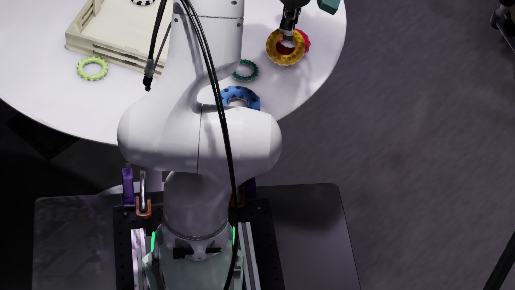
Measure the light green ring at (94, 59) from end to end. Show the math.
Real span ≈ 6.6 cm
Endpoints: (77, 69), (108, 67)
Apparent span = √((108 - 77)² + (69 - 67)²) = 31 px
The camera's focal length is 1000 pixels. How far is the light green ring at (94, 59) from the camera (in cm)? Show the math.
Distance from the camera = focal length · real span / apparent span = 1000 · 6.6 / 31 = 212.9 cm
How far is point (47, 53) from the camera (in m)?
2.197
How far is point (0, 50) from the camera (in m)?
2.190
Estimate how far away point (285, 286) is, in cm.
185.5
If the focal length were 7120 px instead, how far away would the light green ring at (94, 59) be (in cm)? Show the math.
Distance from the camera = focal length · real span / apparent span = 7120 · 6.6 / 31 = 1515.9 cm
